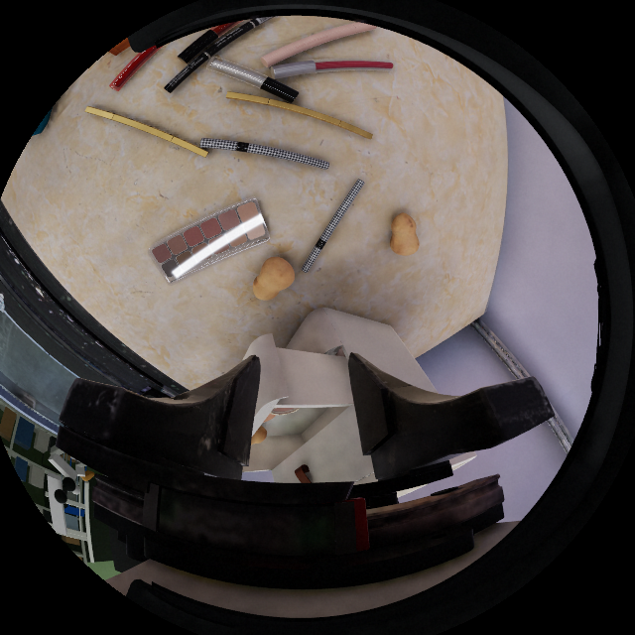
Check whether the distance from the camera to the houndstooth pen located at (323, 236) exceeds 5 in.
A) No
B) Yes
B

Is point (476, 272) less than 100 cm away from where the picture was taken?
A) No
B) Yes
B

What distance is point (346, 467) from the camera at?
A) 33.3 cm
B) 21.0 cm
B

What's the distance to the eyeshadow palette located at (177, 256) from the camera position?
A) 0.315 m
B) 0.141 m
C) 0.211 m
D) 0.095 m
C

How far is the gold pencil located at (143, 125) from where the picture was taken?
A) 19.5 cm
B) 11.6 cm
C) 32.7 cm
B

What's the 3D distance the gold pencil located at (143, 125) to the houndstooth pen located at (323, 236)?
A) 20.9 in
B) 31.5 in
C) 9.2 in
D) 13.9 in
C

